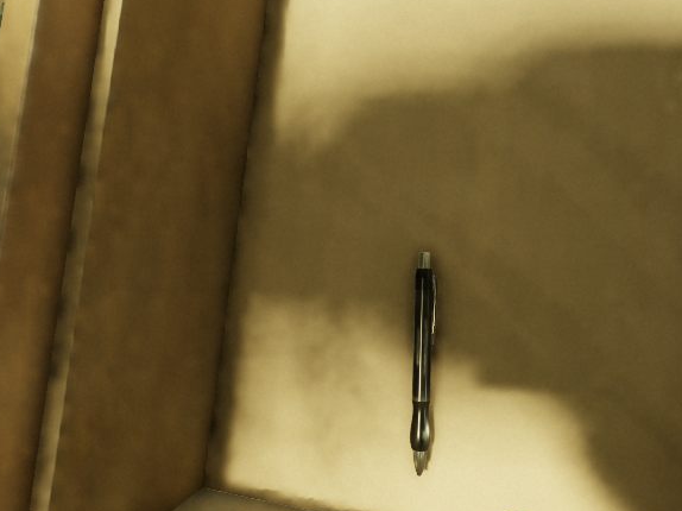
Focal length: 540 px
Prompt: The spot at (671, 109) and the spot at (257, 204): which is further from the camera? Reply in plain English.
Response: The spot at (257, 204) is deeper.

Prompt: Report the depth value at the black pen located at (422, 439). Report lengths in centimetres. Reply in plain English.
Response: 34.4 centimeters.

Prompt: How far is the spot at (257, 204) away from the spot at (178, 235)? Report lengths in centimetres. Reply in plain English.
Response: 8.1 centimeters or so.

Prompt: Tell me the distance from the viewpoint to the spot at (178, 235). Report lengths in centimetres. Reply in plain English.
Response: 32.8 centimeters.

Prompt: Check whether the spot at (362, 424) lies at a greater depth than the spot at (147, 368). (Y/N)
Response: Y

